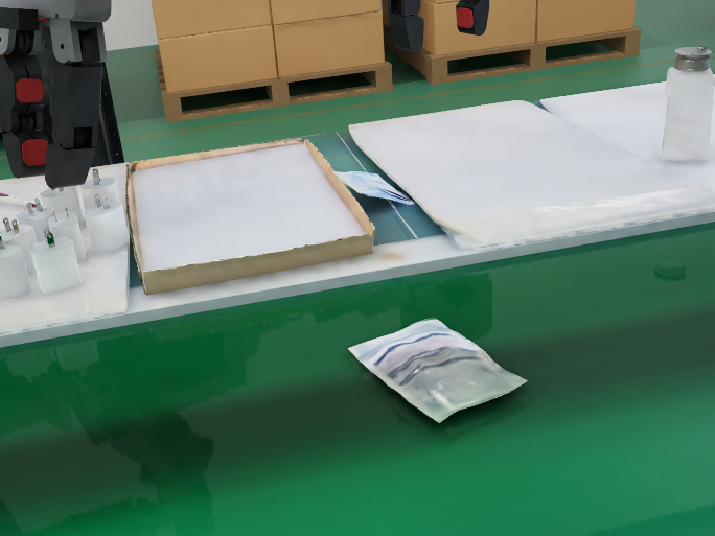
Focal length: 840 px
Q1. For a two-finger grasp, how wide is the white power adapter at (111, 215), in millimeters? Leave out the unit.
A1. 42

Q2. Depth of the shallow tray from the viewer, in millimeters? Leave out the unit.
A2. 1029

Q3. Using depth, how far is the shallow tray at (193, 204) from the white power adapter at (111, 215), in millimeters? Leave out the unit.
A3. 132

